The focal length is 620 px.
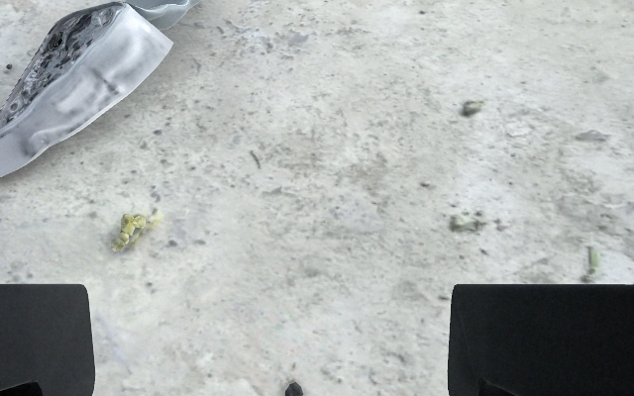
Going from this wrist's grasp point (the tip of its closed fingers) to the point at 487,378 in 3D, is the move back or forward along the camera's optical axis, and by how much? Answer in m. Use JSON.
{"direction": "back", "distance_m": 0.018}

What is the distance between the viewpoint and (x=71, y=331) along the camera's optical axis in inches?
2.86

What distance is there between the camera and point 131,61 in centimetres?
73.5

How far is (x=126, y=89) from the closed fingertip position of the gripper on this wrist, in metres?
0.718

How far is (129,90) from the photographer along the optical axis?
749 mm

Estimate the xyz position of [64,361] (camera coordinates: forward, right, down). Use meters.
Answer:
(0.071, -0.029, 0.019)

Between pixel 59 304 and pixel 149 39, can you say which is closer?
pixel 59 304

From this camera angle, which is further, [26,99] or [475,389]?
[26,99]

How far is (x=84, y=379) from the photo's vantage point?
0.077 meters

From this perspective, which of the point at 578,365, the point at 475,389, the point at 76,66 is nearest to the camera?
the point at 578,365

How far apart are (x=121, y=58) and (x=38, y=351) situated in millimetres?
716

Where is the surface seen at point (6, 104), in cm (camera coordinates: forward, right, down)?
(73.2, -36.9, -11.1)

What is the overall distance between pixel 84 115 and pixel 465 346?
2.424ft

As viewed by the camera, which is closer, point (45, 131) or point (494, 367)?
point (494, 367)

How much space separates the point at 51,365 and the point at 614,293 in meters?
0.057

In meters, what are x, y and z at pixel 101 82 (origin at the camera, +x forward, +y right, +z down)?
(0.728, -0.255, -0.137)

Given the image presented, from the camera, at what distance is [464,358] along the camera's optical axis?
7.1 cm

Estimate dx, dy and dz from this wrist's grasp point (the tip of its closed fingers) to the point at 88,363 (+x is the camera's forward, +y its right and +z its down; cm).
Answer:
(-0.2, -2.3, 0.3)

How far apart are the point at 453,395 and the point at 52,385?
0.154 ft

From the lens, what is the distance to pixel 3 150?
716 mm

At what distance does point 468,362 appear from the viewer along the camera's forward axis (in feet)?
0.228

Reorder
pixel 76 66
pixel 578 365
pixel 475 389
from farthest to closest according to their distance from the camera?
1. pixel 76 66
2. pixel 475 389
3. pixel 578 365

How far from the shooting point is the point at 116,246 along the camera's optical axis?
67.3 centimetres

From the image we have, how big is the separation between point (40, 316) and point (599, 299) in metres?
0.053

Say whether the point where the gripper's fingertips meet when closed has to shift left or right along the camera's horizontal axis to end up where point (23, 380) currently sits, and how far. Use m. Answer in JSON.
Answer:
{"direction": "left", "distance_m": 0.023}

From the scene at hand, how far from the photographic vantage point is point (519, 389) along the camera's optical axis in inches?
2.09

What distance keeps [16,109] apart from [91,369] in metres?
0.734
